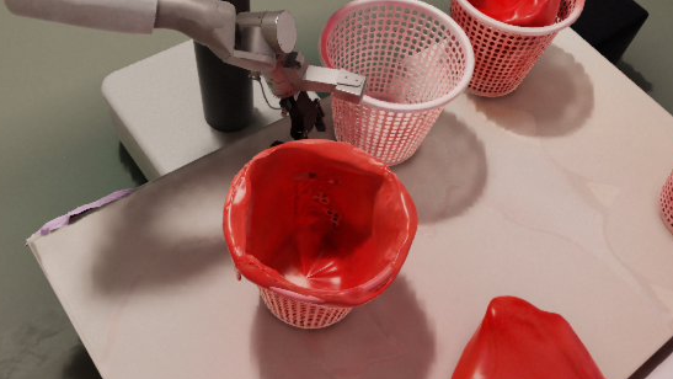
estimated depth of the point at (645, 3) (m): 2.42
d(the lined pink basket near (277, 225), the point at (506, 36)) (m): 0.62
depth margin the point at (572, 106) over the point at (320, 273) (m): 0.32
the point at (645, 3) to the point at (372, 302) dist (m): 1.91
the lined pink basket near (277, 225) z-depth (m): 1.19
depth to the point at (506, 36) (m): 1.32
